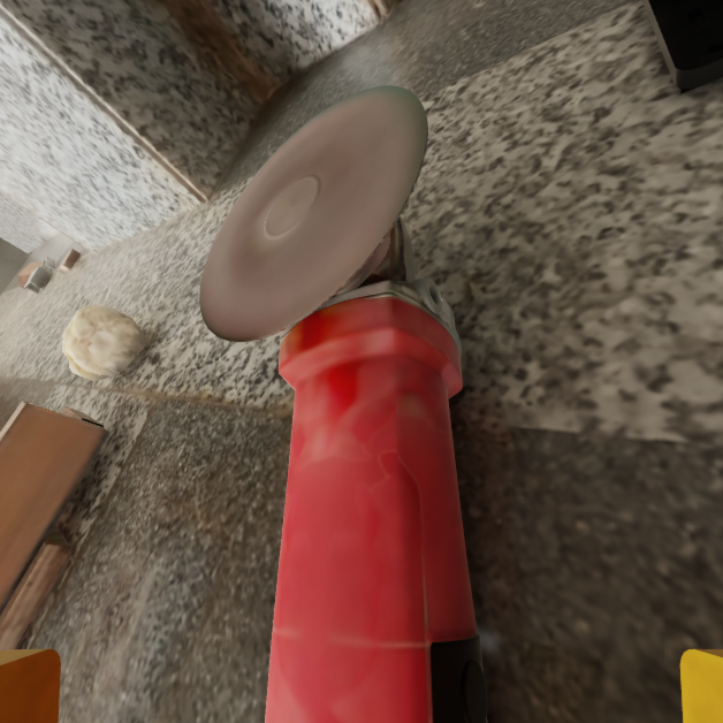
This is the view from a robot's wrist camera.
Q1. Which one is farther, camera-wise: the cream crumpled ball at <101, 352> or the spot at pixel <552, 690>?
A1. cream crumpled ball at <101, 352>

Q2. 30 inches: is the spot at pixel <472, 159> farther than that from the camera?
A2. No.

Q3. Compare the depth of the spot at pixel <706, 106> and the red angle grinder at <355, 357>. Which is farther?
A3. spot at pixel <706, 106>

